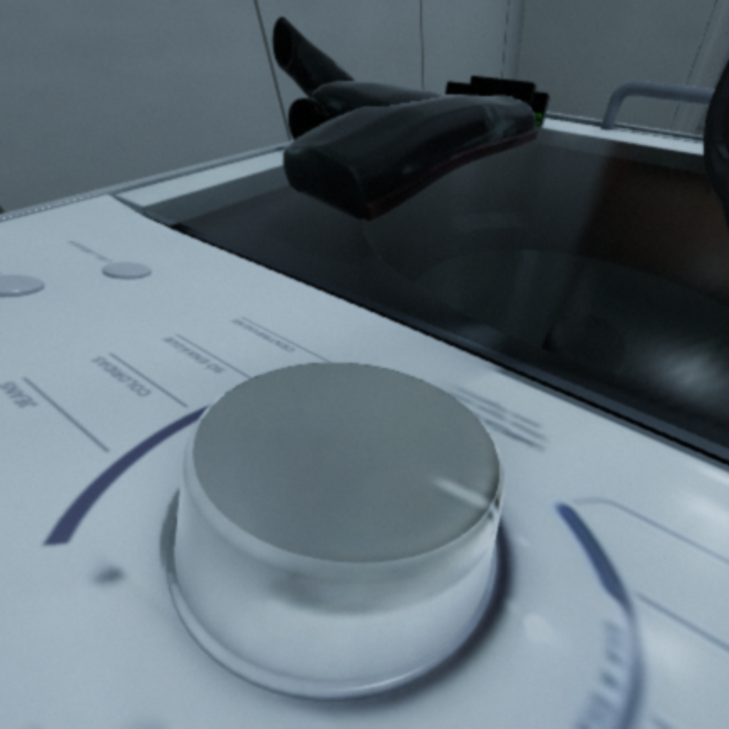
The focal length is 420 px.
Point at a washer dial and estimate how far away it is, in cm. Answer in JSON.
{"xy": [394, 557], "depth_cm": 5.4}
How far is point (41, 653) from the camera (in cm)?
5.6
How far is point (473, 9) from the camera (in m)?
0.762
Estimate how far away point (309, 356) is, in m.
0.138
